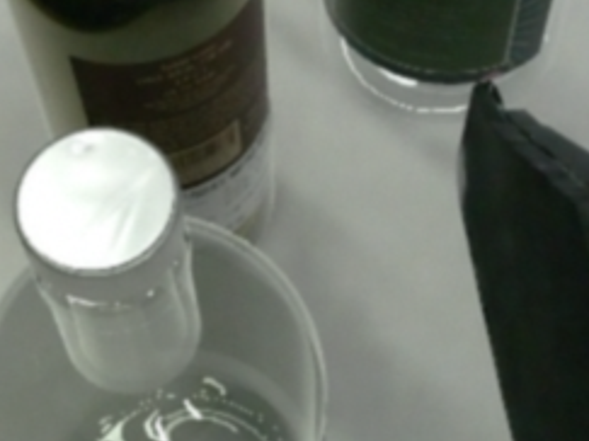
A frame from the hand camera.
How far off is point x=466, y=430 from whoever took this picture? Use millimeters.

517

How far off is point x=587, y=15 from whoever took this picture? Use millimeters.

588

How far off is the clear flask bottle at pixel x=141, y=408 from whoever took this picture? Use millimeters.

347

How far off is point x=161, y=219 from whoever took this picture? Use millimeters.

287

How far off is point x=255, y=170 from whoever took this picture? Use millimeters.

489

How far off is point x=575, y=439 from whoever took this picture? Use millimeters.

121

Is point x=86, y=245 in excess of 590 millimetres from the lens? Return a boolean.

false

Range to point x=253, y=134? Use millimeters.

466

